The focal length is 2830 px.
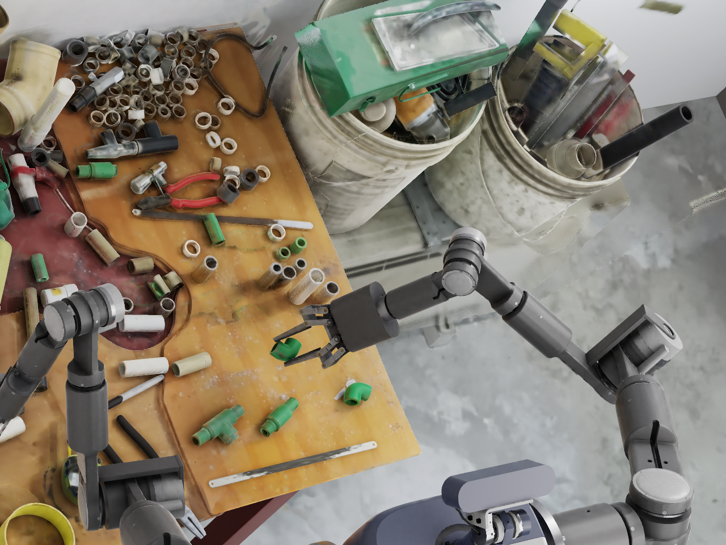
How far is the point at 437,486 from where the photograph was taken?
548.8 centimetres

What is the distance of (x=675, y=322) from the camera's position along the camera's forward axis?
5900 mm

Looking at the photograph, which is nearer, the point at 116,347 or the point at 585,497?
the point at 116,347

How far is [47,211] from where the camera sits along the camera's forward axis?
452.4 centimetres

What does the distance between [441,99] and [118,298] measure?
40.03 inches

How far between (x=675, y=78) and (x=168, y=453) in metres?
1.975

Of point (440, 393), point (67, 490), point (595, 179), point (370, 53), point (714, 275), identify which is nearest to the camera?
point (67, 490)

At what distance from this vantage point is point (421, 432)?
5.525 metres

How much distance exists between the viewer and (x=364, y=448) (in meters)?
4.561

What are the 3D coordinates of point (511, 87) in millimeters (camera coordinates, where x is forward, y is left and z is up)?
(5076, -266, 332)

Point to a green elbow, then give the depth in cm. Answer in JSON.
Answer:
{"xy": [281, 349], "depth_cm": 447.8}

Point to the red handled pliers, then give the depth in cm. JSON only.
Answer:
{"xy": [182, 203], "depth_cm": 459.9}

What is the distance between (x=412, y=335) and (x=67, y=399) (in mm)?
1721

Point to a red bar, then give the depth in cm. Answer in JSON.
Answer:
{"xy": [600, 110], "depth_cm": 494.7}

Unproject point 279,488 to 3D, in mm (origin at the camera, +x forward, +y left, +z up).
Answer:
(4467, 132, -341)

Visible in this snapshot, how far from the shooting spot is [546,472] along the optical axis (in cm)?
378.4

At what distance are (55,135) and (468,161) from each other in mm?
786

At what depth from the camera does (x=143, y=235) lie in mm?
4560

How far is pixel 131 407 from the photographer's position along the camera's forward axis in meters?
4.426

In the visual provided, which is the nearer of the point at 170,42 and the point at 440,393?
the point at 170,42

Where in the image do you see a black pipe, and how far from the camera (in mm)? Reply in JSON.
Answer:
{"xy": [612, 150], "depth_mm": 4900}
